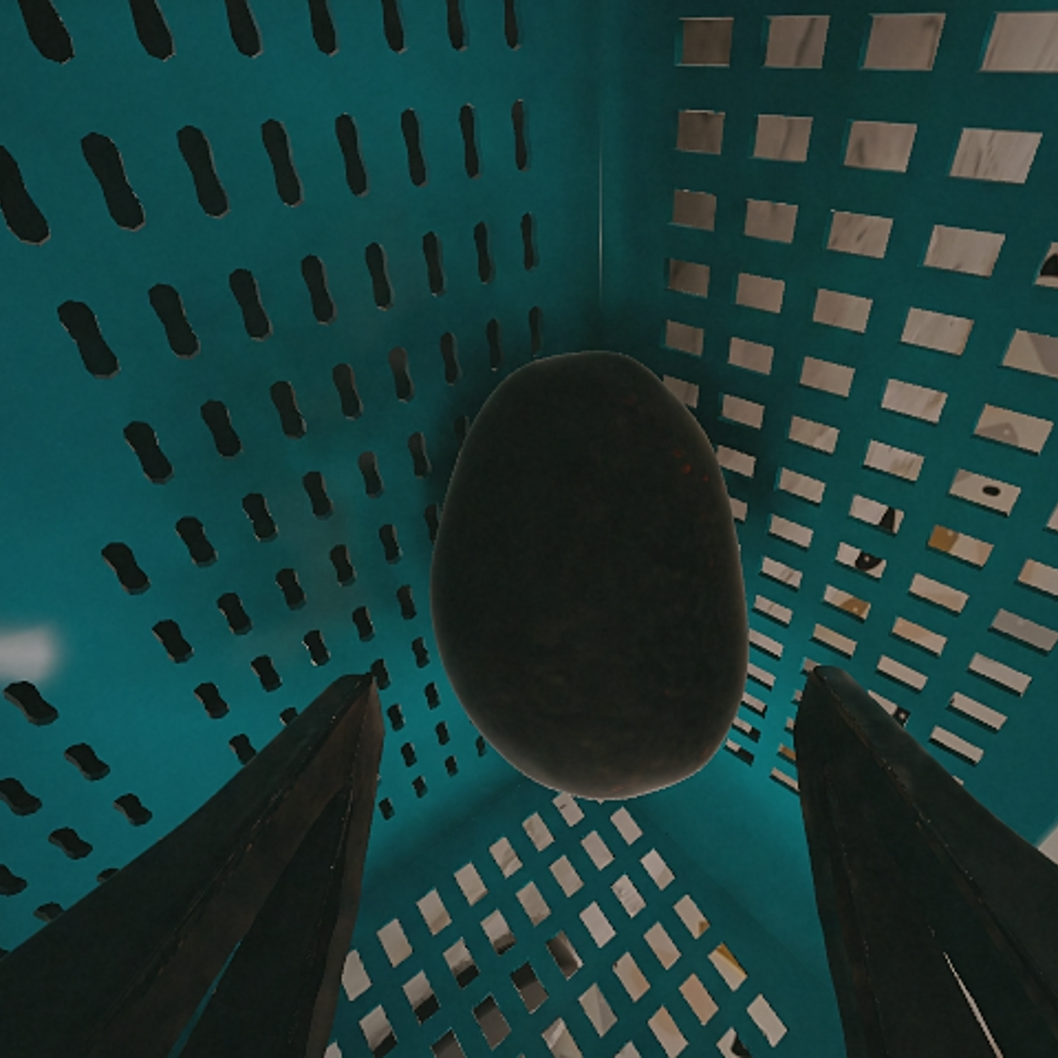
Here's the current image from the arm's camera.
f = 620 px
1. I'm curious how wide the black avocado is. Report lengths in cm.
5.4
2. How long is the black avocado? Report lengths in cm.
7.9
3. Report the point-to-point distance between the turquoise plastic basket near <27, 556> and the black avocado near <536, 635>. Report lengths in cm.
6.7
